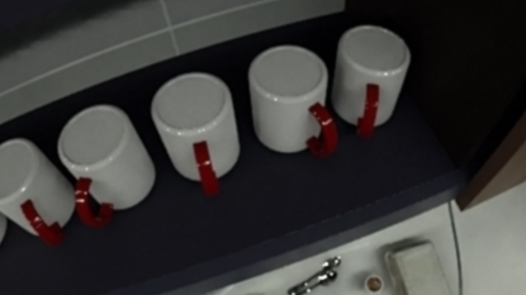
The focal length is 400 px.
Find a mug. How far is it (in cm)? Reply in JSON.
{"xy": [110, 163], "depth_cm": 37.4}
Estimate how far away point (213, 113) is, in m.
0.38
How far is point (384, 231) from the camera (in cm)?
107.1
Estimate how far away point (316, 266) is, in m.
1.06
